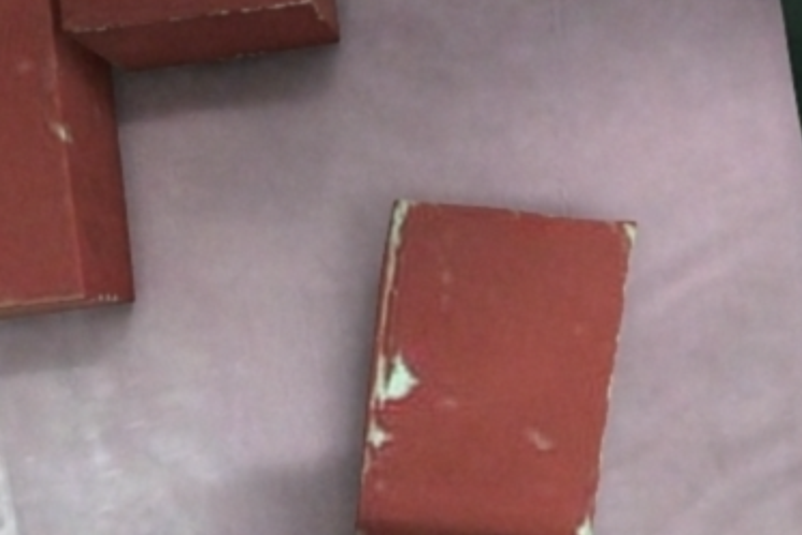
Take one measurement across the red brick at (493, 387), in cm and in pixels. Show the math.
Real size ≈ 11.0 cm
Edge pixels: (370, 373), (608, 401)
Size in the image = sqrt((608 - 370)^2 + (401 - 373)^2) = 240 px
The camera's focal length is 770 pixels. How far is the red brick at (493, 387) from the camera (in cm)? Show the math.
Depth = focal length * real size / size in the image = 770 * 11.0 / 240 = 35.3 cm
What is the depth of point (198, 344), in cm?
41.2
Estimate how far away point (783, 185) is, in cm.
40.6
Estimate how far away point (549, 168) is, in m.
0.408
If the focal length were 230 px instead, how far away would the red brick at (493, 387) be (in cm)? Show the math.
Depth = focal length * real size / size in the image = 230 * 11.0 / 240 = 10.5 cm
